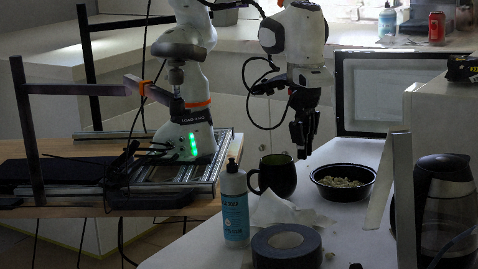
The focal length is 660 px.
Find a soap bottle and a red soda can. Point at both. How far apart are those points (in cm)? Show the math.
Soap bottle: pixel (234, 231), depth ≈ 149.6 cm
Red soda can: pixel (436, 17), depth ≈ 257.5 cm
Difference across the image ≈ 103.8 cm
Depth difference = 257.5 − 149.6 = 107.9 cm
Total distance = √(difference across the image² + depth difference²) = √(103.8² + 107.9²) = 149.7 cm
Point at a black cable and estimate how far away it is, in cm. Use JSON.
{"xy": [157, 155], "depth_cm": 177.1}
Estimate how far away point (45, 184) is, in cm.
186.8
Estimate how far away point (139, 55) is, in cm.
295.9
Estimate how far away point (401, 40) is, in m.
2.739
